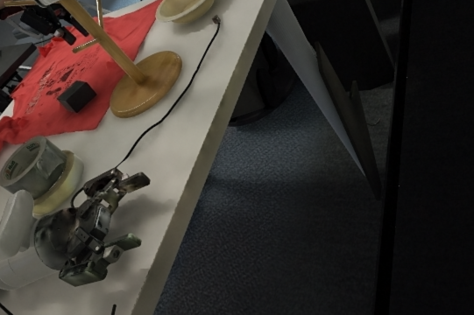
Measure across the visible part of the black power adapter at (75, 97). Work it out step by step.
Physical span ≈ 7.0 cm
Opposite edges: (64, 107), (89, 85)
Apparent span = √((89 − 64)² + (107 − 85)²) = 33 px
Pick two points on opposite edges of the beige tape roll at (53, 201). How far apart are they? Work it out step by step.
Physical span ≈ 10.7 cm
Opposite edges: (44, 214), (76, 155)
Apparent span = √((76 − 44)² + (214 − 155)²) = 67 px
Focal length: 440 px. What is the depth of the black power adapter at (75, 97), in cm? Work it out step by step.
Distance = focal length × physical span ÷ apparent span = 440 × 7.0 ÷ 33 = 93.3 cm
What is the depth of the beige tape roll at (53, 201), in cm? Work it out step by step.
Distance = focal length × physical span ÷ apparent span = 440 × 10.7 ÷ 67 = 70.3 cm
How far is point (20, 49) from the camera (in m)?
1.33
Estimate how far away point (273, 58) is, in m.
1.89
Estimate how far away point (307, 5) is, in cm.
136.7
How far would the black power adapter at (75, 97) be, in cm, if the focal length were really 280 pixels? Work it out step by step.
Distance = focal length × physical span ÷ apparent span = 280 × 7.0 ÷ 33 = 59.4 cm
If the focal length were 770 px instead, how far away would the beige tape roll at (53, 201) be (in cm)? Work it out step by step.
Distance = focal length × physical span ÷ apparent span = 770 × 10.7 ÷ 67 = 123.0 cm
